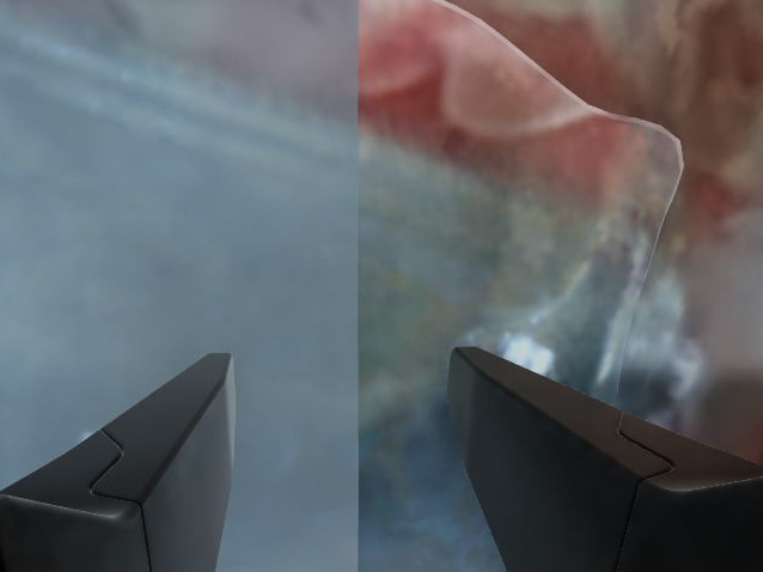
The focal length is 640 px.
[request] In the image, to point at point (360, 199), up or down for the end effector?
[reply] up
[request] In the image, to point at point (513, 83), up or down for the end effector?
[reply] up
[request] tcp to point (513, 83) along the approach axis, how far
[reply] 2.9 cm
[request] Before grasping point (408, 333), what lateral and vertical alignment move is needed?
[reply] 1.5 cm to the right and 0.1 cm up
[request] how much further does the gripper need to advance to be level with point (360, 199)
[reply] 2.3 cm
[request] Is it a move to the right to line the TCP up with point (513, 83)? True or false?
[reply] true
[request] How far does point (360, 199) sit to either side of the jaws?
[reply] 0.6 cm to the right
